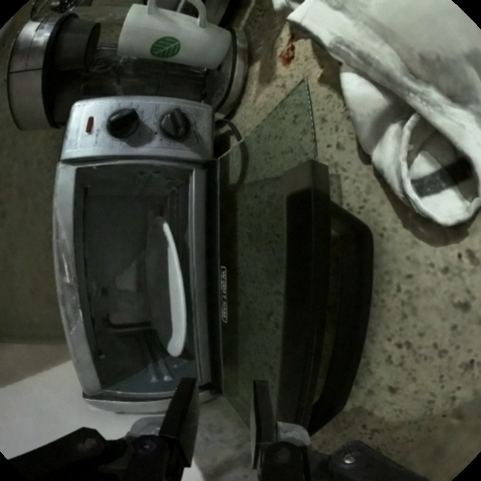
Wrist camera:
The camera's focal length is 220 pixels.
(1) How far left or right should I steer the arm to line up with the coffee maker drip plate near column 208, row 84?
Solution: The lateral offset of the coffee maker drip plate near column 208, row 84 from the gripper fingertips is 4.3 cm left.
(2) Robot, how far are your fingertips from the dark cylinder near column 83, row 52?
Solution: The separation between the fingertips and the dark cylinder near column 83, row 52 measures 34.9 cm.
(3) How far must I push the gripper forward so the fingertips line up with the white plate near column 166, row 313?
Solution: The fingertips would draw even with the white plate near column 166, row 313 after a forward move of 26.4 cm.
(4) What up/down adjustment of the end effector, in its own frame, centers it on the tall white mug near column 201, row 49?
Solution: The up/down offset of the tall white mug near column 201, row 49 from the tool axis, in the gripper's own frame, is 32.4 cm up.
(5) For a straight-on approach to the point at column 166, row 35, what lateral and vertical repositioning does the gripper need first?
Solution: In its own frame, the gripper should go toward the point at column 166, row 35 by 8.6 cm left and 32.6 cm up.
(6) Determine the lateral and vertical displacement of the end effector required to align it with the point at column 315, row 64 in the gripper's frame.
Solution: Depth aside, aligning with the point at column 315, row 64 needs a move of 7.2 cm right and 22.2 cm up.
(7) Estimate how far the white plate near column 166, row 313 sits to the left or right of the gripper tips.
Solution: The horizontal offset in the image from the tool tip to the white plate near column 166, row 313 is 12.0 cm left.
